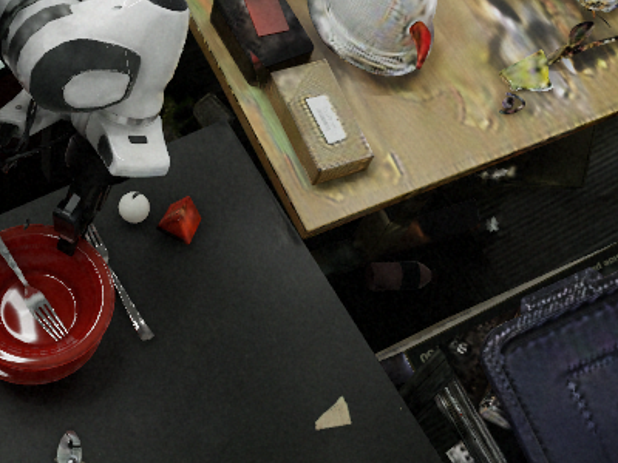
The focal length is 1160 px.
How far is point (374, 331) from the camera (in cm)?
235.9
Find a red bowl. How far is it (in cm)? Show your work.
Pixel: (82, 315)
Edge pixels: (35, 223), (35, 368)
Span in the image = 368 − 223 = 145 px
Actual span ≈ 17.6 cm
Depth = focal length × actual span ÷ span in the image = 1160 × 17.6 ÷ 145 = 140.8 cm
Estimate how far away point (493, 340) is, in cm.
141.6
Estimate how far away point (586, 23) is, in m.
1.741
